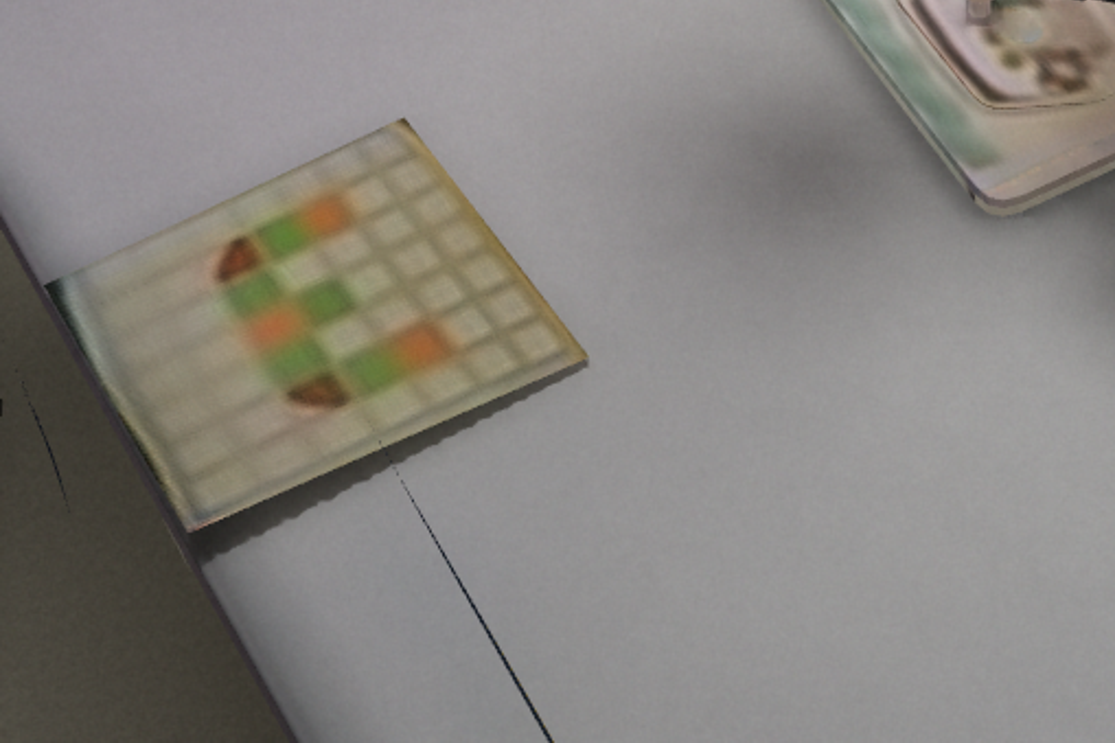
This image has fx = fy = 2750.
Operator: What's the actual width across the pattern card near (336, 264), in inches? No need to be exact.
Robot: 4
